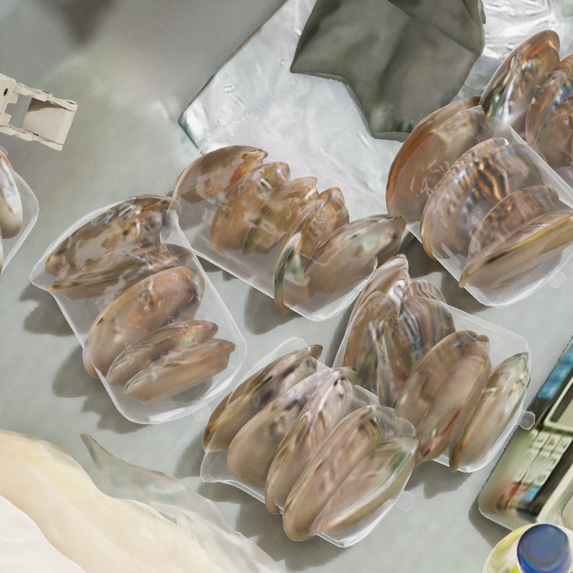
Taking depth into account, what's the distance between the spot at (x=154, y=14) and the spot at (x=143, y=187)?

0.5 ft.

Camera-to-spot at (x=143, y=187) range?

5.9 ft.

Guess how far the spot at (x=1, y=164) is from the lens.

5.6 ft.

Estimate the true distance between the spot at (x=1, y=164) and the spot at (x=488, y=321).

1.2 ft.

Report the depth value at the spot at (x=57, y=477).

5.3 ft.

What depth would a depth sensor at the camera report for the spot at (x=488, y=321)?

5.6 ft.

